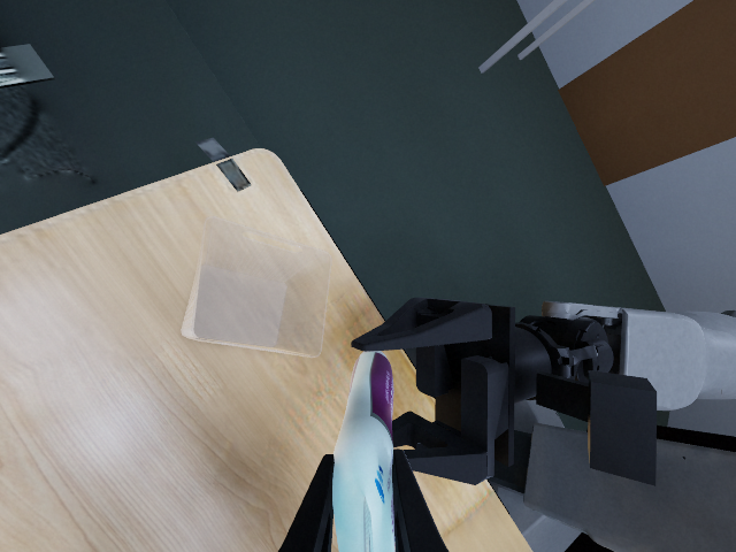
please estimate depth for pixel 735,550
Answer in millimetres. Maybe 418 mm.
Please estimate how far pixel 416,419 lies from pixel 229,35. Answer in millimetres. Best guess: 1353 mm.
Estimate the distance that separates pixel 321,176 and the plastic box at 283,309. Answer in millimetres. I'd say 894 mm.
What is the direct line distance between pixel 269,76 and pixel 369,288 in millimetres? Roughly 840 mm in a straight line.
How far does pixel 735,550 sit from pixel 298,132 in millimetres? They're about 1363 mm apart.
